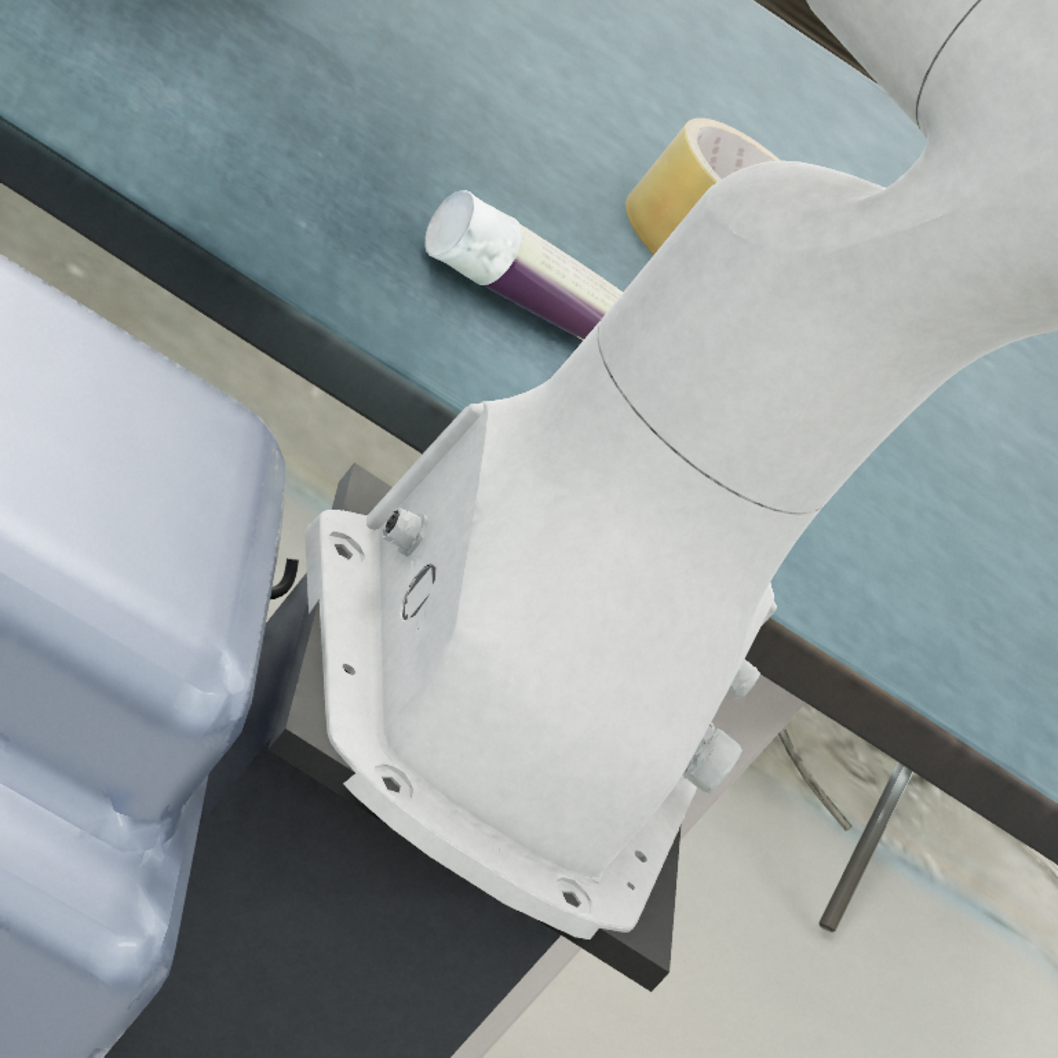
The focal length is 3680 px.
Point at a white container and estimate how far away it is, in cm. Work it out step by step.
Location: (566, 307)
Opposite edges: (537, 315), (571, 257)
Size in pixels = √((571 − 537)² + (315 − 257)²) = 67 px
Real size ≈ 3.2 cm
Depth = focal length × real size ÷ size in pixels = 3680 × 3.2 ÷ 67 = 175.8 cm
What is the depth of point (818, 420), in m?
1.334
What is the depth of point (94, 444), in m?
1.330
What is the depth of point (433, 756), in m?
1.328
